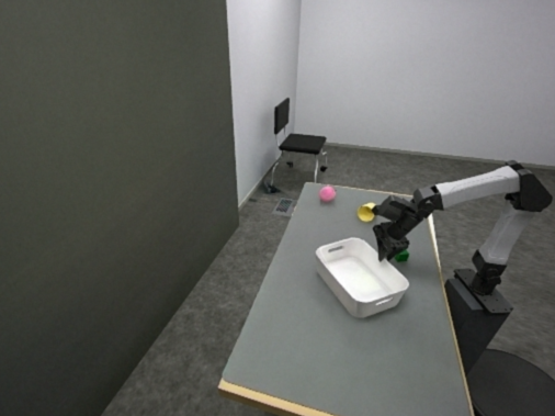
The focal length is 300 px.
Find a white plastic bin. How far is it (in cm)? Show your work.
Pixel: (363, 298)
Edge pixels: (327, 244), (390, 308)
Size in the image = √((390 − 327)² + (308 − 244)²) = 90 px
Real size ≈ 29.8 cm
Depth = focal length × real size ÷ size in the image = 300 × 29.8 ÷ 90 = 99.3 cm
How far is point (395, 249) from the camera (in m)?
0.979
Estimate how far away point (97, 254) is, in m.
1.227
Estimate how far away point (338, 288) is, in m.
0.979
